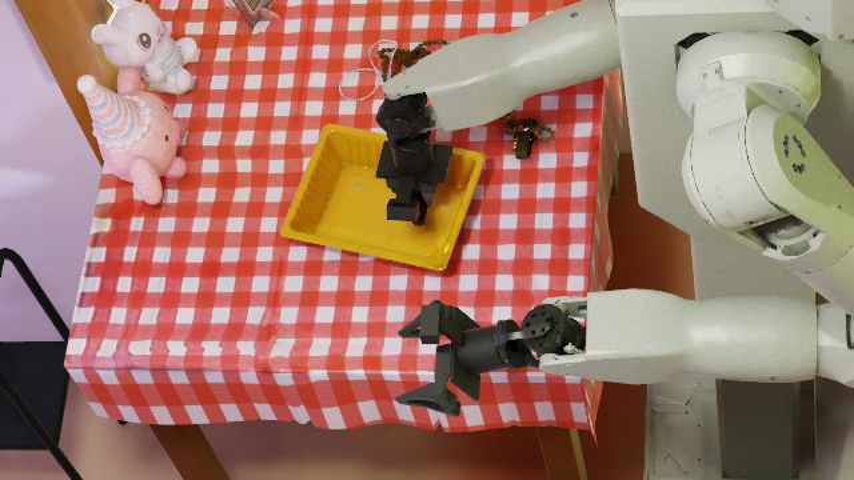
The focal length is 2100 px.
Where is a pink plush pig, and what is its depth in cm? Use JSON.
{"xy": [130, 116], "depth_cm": 310.6}
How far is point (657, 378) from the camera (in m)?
2.56
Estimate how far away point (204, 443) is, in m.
3.49
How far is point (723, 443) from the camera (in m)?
3.26
